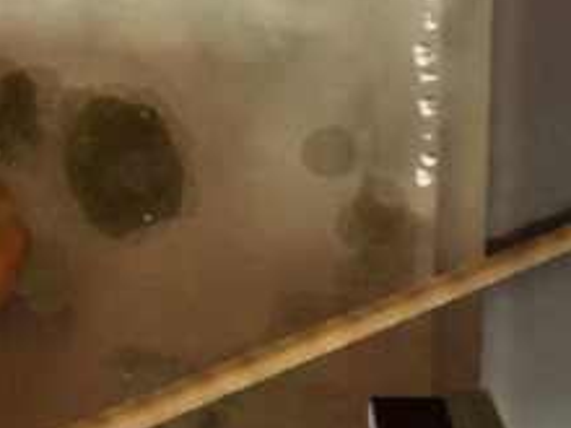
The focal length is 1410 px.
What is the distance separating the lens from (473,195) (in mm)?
405

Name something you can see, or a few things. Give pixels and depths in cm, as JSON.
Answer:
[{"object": "long wooden stick", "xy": [208, 387], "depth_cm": 37.4}]

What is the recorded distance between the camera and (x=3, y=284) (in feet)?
1.71

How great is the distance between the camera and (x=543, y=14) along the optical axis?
372 mm

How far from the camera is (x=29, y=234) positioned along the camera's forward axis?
0.52 m

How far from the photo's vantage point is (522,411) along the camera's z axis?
14.98 inches

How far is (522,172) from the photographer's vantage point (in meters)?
0.38
